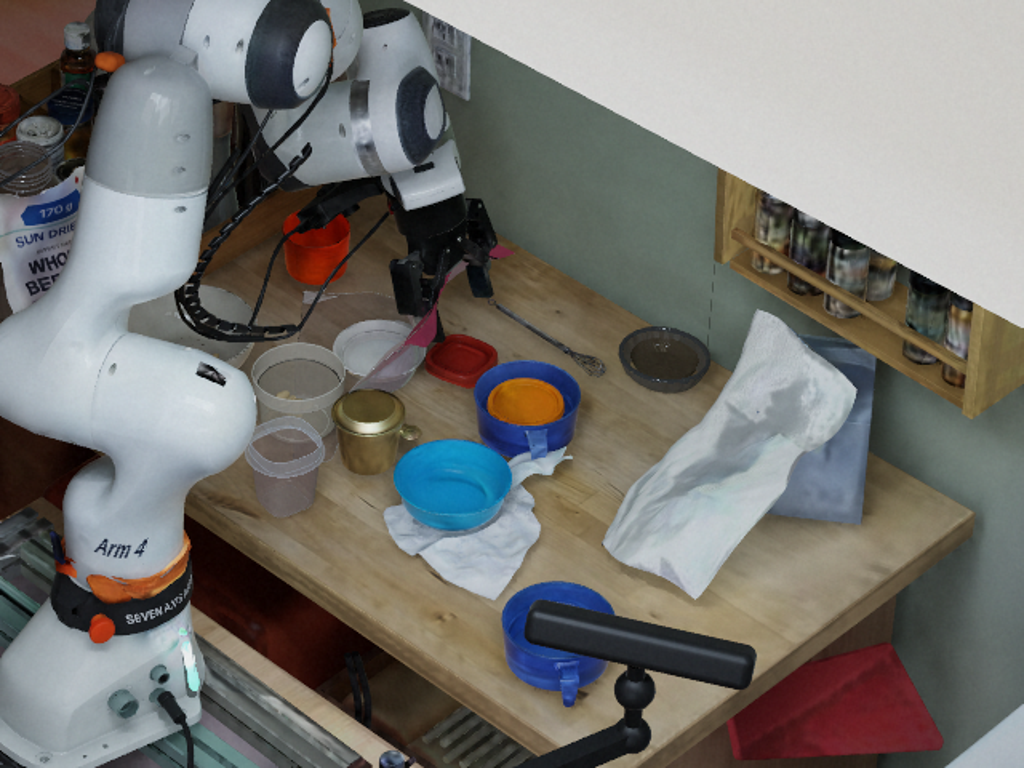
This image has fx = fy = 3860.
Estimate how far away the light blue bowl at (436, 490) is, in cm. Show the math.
True size ≈ 11.4 cm
Edge pixels: (395, 484), (511, 484)
Apparent size = 511 - 395 = 116 px
Distance from the camera = focal length · true size / apparent size = 3860 · 11.4 / 116 = 379.3 cm
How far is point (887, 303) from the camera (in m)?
3.75
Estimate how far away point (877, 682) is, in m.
3.92
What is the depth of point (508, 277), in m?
4.12
